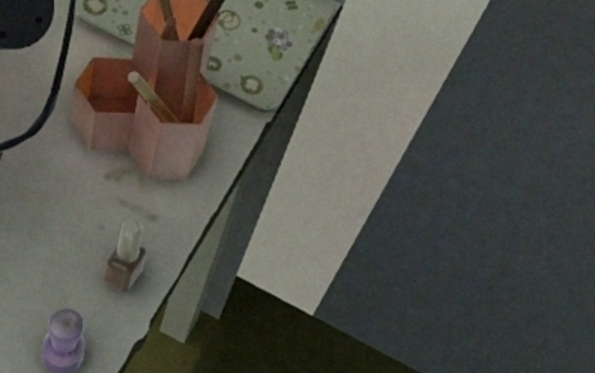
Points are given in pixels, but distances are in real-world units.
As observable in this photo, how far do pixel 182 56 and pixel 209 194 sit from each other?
12.4cm

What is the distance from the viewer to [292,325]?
1.760 metres

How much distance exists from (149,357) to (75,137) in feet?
2.494

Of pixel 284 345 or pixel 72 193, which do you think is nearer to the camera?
pixel 72 193

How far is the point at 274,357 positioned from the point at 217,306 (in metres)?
0.115

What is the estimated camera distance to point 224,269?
1.614 meters

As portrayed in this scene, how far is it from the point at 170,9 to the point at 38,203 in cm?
18.7

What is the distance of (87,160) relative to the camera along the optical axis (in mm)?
974

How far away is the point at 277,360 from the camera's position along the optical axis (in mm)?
1727

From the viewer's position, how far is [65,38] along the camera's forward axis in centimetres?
88.3

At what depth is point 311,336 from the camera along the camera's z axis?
5.769 ft

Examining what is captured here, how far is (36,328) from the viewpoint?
89.2cm

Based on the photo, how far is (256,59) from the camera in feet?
3.460

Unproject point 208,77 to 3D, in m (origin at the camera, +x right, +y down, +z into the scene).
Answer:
(-0.078, -0.095, 1.033)

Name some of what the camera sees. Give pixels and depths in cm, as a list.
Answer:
- brown pencil (191, 92): 92.8 cm
- purple nail polish bottle (72, 361): 86.3 cm

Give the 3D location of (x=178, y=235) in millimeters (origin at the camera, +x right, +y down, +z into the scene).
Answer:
(-97, 40, 957)
